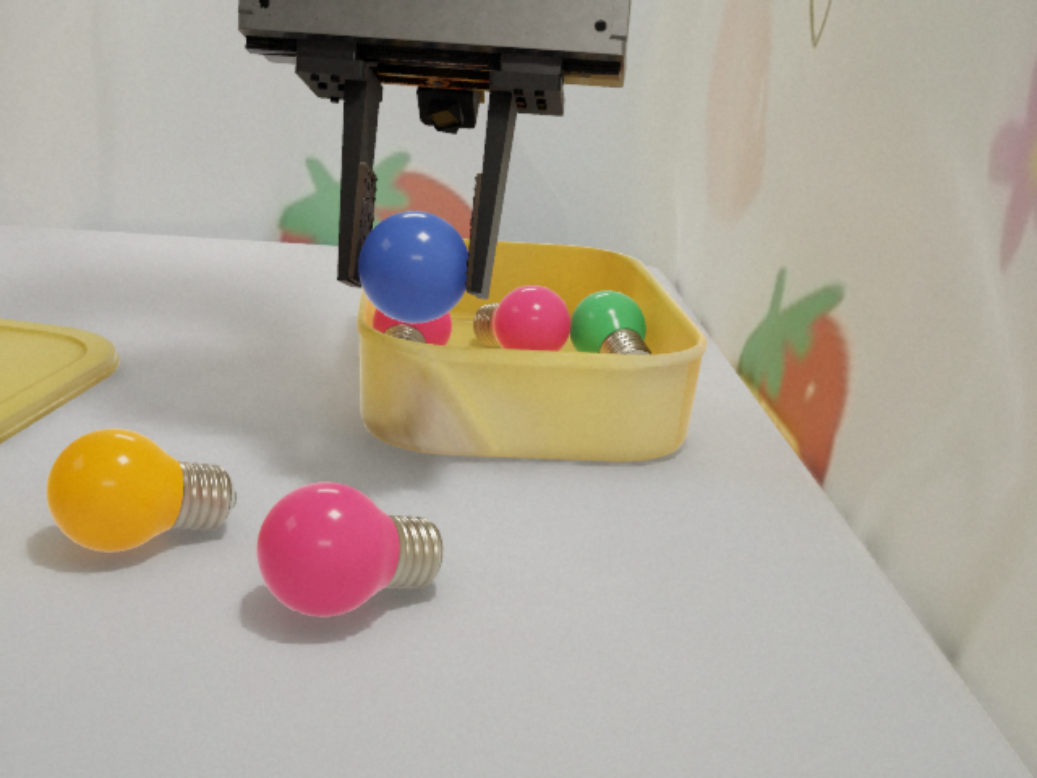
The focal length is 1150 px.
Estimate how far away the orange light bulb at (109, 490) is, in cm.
40.5
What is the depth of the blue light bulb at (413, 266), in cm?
44.2
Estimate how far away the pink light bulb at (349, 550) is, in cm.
36.5
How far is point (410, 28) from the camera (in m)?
0.43
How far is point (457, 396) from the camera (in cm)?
50.1
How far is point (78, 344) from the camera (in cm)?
60.9
